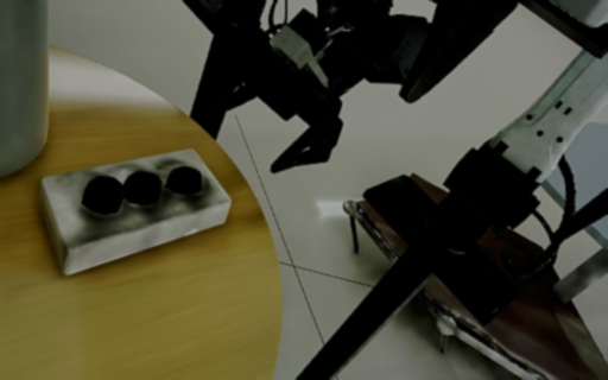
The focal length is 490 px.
<question>how wide the white rectangular block is? No need to be exact.</question>
<answer>Just about 0.09 m.</answer>
<question>How long is the white rectangular block, measured along its longest visible side? No need to be exact.</question>
<answer>That's around 0.16 m.</answer>
<question>What's the depth of the white rectangular block in this frame? No need to be exact.</question>
<answer>I'd estimate 0.42 m.</answer>
